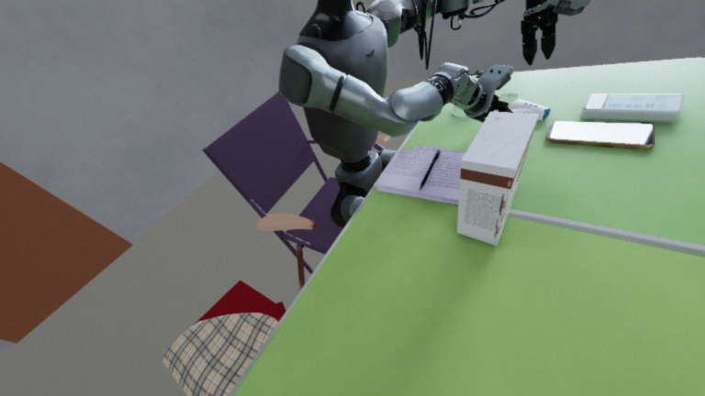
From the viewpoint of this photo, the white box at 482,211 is 40.5 centimeters away.
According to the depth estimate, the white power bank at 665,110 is 49.4 centimeters from the camera.
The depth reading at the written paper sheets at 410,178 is 62.1 centimeters.
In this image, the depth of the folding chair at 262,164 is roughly 98.4 centimeters.
